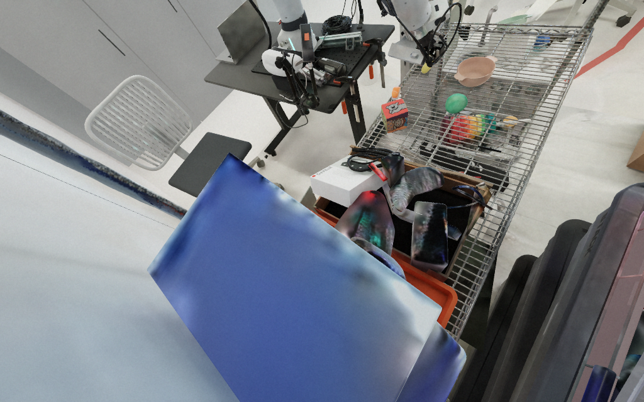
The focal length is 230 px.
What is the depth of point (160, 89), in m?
1.427
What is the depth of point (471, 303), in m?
0.600
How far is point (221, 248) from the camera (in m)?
0.268
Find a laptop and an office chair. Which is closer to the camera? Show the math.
Laptop: pixel (244, 22), depth ≈ 133.6 cm
Office chair: pixel (216, 148), depth ≈ 156.4 cm
Compare the depths: 133.6 < 156.4
Closer to the camera: laptop
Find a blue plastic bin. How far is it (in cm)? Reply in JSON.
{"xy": [300, 304], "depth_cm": 22.3}
